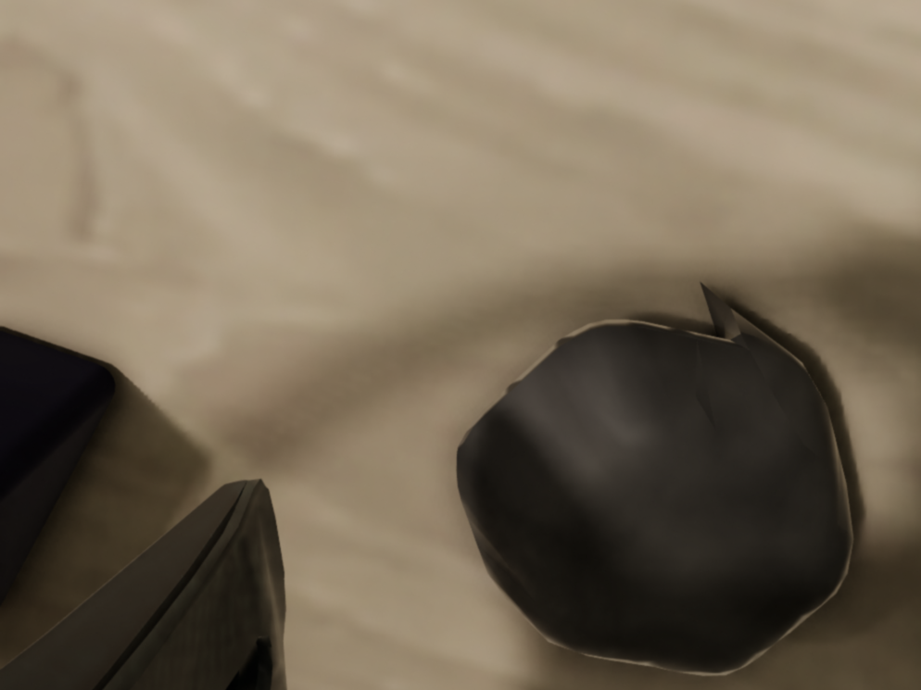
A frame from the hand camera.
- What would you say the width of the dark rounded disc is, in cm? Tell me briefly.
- The dark rounded disc: about 4.8 cm.
